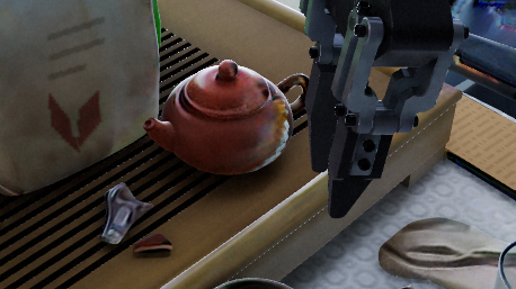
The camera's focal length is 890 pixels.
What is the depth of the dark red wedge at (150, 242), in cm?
53.4
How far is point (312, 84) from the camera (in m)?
0.416
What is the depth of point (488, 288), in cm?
57.6
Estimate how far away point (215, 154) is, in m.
0.563
